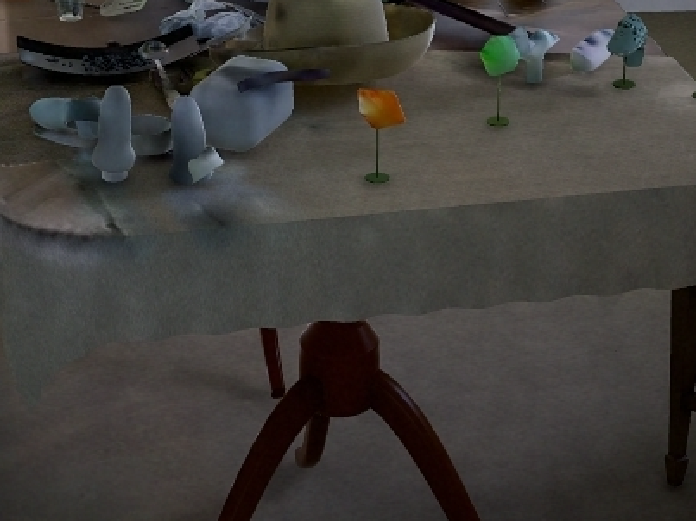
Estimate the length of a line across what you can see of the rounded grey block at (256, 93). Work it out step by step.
Real size: about 11.2 cm
Endpoints: (229, 60), (281, 123)
Apparent size = sqrt((281 - 229)^2 + (123 - 60)^2) = 82 px
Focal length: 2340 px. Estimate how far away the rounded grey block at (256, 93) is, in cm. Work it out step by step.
Distance from the camera = focal length * real size / apparent size = 2340 * 11.2 / 82 = 319.6 cm
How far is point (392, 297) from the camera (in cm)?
298.1
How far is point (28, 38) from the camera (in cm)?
339.8
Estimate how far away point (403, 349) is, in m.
4.219
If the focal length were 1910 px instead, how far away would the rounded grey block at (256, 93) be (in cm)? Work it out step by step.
Distance from the camera = focal length * real size / apparent size = 1910 * 11.2 / 82 = 260.9 cm
